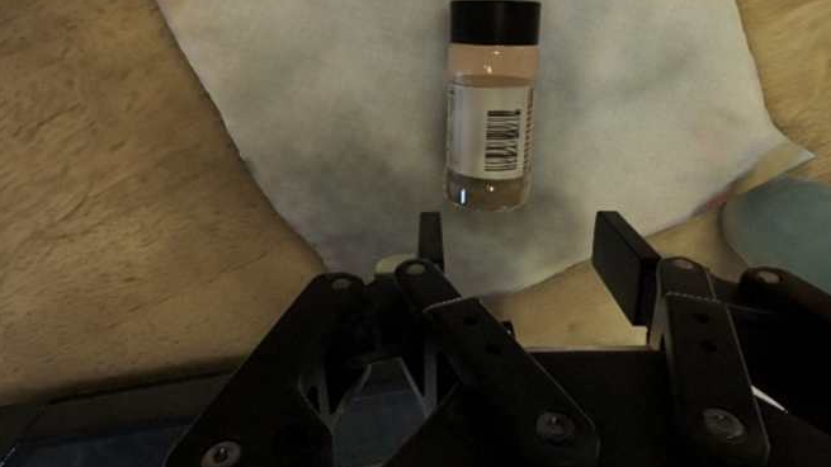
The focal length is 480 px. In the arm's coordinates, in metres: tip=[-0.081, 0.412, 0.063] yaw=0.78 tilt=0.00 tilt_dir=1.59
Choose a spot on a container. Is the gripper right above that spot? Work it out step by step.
Container: at (480, 81)
Where the gripper would land: (491, 172)
Gap right in the picture ~ -0.006 m
Gap up in the picture ~ 0.044 m
Picture right, in the arm's axes = (cos(yaw), sin(yaw)) = (cos(0.78), sin(0.78)) = (0.711, 0.703)
Picture up, in the arm's axes = (-sin(yaw), cos(yaw)) = (-0.703, 0.711)
Move = gap right * picture right + gap up * picture up = -0.006 * (0.711, 0.703) + 0.044 * (-0.703, 0.711) = (-0.035, 0.027) m
New position = tip + move = (-0.081, 0.412) + (-0.035, 0.027) = (-0.116, 0.439) m
Distance to move = sqrt((-0.035)**2 + 0.027**2) = 0.044 m
Lined up (within 0.02 m)? 0.044 >= 0.02, so no
